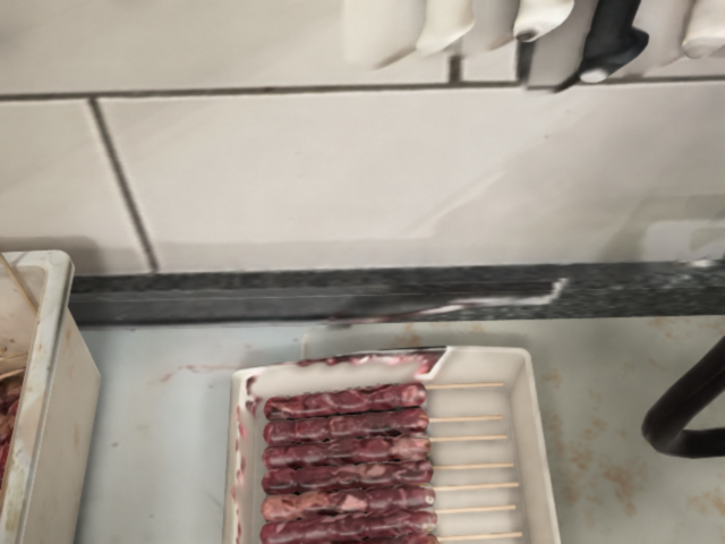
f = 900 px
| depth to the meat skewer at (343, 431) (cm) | 80.4 |
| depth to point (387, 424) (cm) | 80.6 |
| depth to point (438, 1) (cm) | 58.3 |
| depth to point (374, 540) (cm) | 74.8 |
